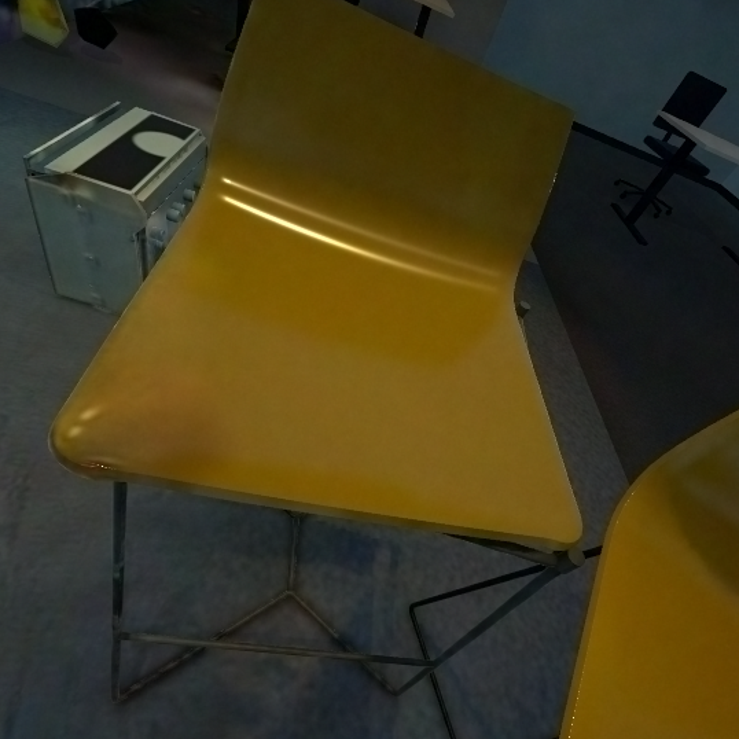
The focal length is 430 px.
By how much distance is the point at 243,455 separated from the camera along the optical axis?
32.6 centimetres

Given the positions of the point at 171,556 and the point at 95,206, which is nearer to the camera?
the point at 171,556

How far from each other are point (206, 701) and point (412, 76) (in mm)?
1041

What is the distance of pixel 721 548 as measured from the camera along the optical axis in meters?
0.369

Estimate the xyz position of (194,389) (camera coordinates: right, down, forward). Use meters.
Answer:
(-0.138, 0.016, 0.355)

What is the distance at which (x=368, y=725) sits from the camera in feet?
2.723

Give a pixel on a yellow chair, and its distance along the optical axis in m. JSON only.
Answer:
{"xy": [287, 254], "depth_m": 0.526}

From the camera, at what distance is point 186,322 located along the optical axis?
15.58 inches

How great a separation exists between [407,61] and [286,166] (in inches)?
7.09

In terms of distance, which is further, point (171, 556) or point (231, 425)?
point (171, 556)

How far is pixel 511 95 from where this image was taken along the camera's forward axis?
50.2 centimetres

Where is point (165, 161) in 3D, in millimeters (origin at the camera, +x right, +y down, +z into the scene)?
(-548, -563, 1226)

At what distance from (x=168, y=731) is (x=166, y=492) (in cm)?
45.0

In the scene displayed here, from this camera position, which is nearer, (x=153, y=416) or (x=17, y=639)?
(x=153, y=416)

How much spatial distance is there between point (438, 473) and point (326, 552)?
0.759m

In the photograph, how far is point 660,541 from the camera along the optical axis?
370 millimetres

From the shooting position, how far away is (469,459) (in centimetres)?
39.8

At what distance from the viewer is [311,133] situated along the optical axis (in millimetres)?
522
